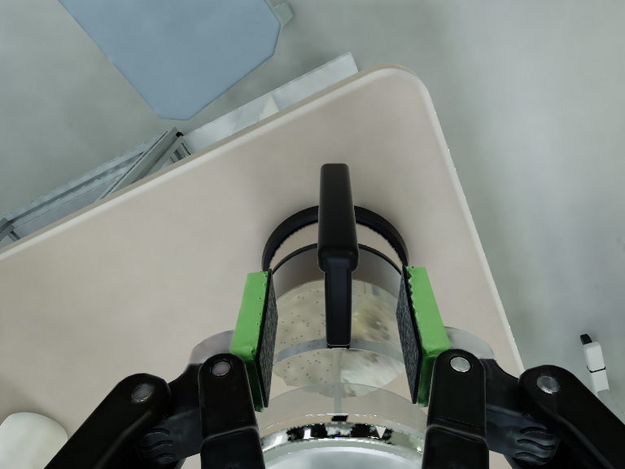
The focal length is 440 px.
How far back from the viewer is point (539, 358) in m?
1.611

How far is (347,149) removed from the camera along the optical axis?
10.56 inches

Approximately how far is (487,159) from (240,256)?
1073mm

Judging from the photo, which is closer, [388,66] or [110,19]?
[388,66]

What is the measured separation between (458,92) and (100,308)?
1039mm

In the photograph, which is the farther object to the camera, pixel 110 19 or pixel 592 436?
pixel 110 19

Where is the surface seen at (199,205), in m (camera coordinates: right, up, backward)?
(-0.075, 0.019, -0.291)

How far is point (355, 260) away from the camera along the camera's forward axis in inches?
6.43

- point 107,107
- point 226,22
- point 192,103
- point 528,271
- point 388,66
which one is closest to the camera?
point 388,66

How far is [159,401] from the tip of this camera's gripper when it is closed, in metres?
0.070

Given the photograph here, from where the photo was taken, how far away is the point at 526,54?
3.507ft

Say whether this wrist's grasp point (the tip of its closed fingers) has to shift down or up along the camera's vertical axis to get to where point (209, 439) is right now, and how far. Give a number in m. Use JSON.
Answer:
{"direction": "down", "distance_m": 0.022}

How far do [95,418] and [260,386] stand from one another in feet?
0.134

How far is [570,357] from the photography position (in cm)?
160.2

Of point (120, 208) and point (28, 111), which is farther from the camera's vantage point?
point (28, 111)

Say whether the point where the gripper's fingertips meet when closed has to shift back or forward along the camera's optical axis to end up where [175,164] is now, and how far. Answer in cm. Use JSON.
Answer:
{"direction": "forward", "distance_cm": 13.5}

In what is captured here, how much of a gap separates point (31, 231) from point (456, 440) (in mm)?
1391

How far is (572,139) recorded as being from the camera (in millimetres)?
1177

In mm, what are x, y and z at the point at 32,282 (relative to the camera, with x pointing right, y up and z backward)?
(-212, -36, -330)

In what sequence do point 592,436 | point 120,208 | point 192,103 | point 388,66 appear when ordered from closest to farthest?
point 592,436
point 388,66
point 120,208
point 192,103

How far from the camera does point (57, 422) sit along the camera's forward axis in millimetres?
419

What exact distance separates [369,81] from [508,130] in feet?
3.487

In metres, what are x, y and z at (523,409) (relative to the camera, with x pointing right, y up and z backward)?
(0.048, -0.040, -0.100)

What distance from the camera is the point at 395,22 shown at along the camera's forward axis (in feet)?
3.413

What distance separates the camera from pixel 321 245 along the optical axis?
0.166 meters

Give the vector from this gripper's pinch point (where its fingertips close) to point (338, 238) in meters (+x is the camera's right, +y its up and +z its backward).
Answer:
(0.002, 0.018, -0.015)

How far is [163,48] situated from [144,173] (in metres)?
0.310
